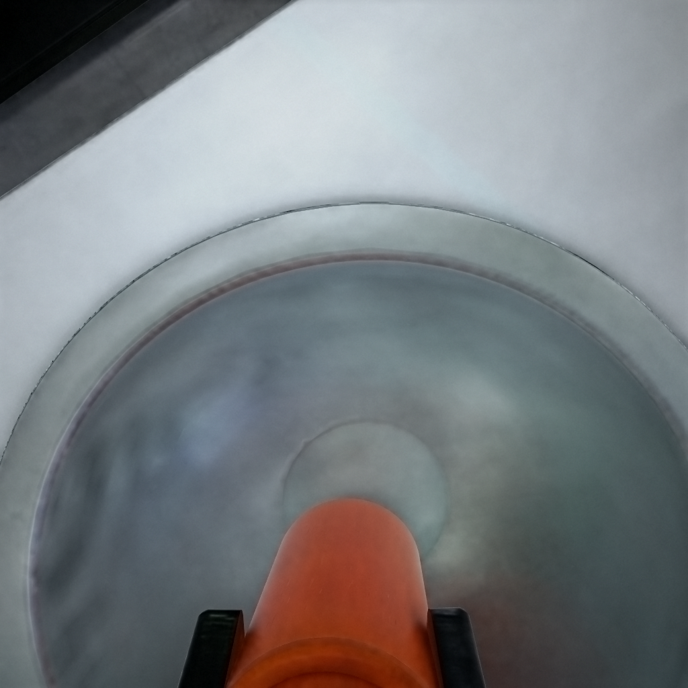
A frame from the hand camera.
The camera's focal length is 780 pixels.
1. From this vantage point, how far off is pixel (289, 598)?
13.1 centimeters.
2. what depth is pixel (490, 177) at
15.5 centimeters.
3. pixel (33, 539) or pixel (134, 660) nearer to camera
Pixel (33, 539).
